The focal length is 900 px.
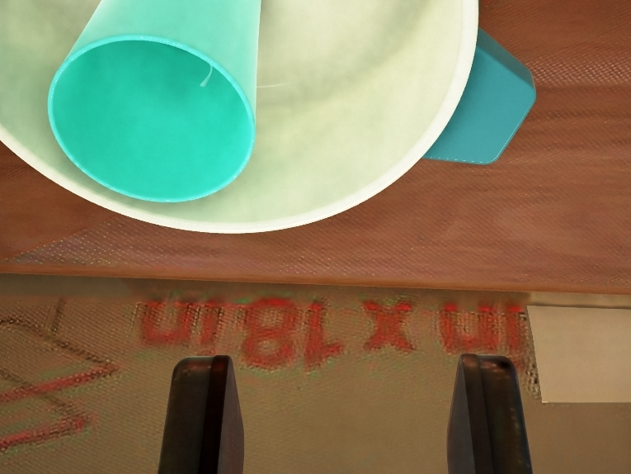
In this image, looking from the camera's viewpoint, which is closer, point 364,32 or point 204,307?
point 364,32

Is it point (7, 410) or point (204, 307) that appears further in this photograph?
point (204, 307)

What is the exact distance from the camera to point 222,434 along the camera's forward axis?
0.105 meters

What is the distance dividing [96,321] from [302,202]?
16.3 centimetres

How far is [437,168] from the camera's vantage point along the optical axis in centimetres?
30.4

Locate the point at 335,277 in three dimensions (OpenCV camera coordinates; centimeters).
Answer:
(0.8, 1.6, 34.4)

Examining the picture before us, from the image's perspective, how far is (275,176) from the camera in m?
0.256

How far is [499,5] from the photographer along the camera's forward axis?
26.0cm

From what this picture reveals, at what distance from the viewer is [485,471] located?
0.328 ft

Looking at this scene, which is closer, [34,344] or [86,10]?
[86,10]

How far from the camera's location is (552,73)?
0.902 feet

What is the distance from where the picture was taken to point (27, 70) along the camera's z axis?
0.242m

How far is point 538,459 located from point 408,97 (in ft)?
0.528

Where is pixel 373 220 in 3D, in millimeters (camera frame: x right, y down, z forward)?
(21, -6, 322)

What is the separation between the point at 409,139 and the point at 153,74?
7.8cm

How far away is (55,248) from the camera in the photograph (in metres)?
0.342

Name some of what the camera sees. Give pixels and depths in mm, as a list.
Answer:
- cyan cup (190,112): 249 mm

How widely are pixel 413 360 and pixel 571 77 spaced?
0.133 metres
